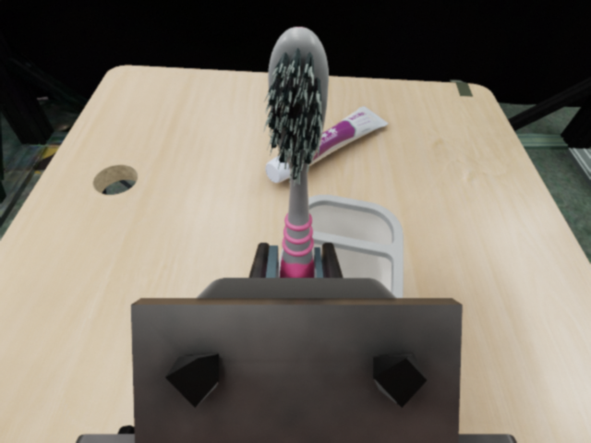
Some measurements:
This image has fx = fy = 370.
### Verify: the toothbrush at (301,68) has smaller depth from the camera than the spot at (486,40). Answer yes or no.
yes

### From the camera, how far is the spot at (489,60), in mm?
1525 mm

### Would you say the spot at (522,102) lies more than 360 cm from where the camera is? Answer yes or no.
no

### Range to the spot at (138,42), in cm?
142 cm

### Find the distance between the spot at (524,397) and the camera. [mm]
302 mm

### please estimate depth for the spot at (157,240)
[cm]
38 cm

